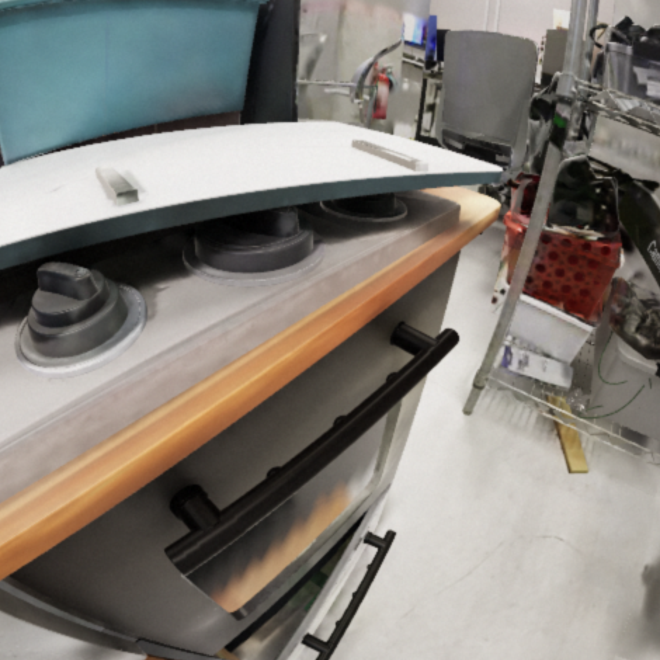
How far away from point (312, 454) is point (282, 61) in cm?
33.4

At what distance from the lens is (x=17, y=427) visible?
0.072 meters

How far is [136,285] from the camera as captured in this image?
0.127 metres

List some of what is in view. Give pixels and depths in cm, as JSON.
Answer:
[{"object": "detached white cabinet door", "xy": [134, 191], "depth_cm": 10.6}, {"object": "teal planter box", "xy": [143, 65], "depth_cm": 22.1}, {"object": "stove knob", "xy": [62, 327], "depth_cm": 9.0}]

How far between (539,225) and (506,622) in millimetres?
676

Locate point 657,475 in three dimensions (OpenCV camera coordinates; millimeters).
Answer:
(791, 391, 632)

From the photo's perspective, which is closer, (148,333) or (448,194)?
(148,333)

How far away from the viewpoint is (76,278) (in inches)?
3.57

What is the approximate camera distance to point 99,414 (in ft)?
0.285

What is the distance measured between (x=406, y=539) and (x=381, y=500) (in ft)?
0.708

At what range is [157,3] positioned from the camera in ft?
0.626

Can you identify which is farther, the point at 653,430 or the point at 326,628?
the point at 653,430

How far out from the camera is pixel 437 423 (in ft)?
2.665

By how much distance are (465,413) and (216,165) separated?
815 mm

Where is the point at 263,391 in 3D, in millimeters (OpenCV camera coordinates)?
(-22, 20, 121)

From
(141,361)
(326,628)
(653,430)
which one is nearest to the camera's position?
(141,361)

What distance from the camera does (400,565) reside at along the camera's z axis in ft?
1.828

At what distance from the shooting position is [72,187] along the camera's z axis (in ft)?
0.412
